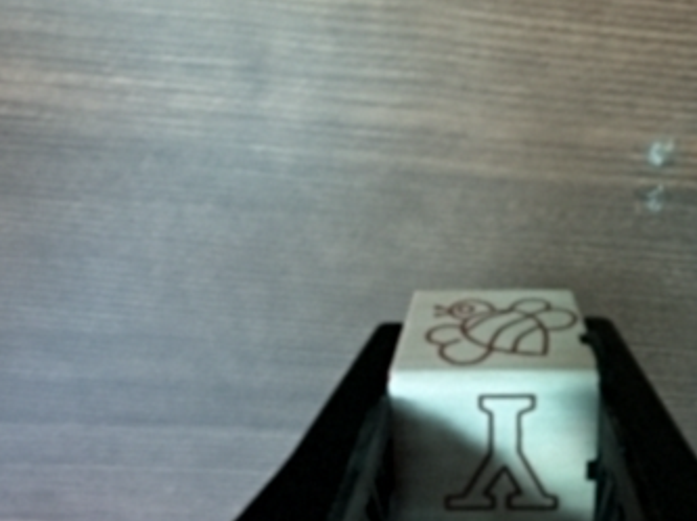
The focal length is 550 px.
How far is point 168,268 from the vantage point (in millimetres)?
166

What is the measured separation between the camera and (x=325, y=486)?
0.222 ft

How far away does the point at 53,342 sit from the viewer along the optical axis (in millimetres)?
181

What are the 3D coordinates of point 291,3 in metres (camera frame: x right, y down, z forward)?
(-0.011, -0.064, 0.134)

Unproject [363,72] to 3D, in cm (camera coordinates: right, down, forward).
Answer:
(0.6, -4.8, 13.5)

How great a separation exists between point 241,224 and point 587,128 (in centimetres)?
9.4

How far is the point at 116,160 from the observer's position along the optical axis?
0.16 meters

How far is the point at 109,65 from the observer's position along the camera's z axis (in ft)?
0.49

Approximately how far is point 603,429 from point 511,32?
0.10 meters

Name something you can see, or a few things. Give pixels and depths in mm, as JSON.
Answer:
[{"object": "white cube", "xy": [501, 444], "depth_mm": 79}]

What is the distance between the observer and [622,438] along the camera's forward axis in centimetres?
6.2

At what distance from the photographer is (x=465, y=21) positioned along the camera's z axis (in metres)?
0.12

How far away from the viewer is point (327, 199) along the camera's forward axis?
0.488 ft
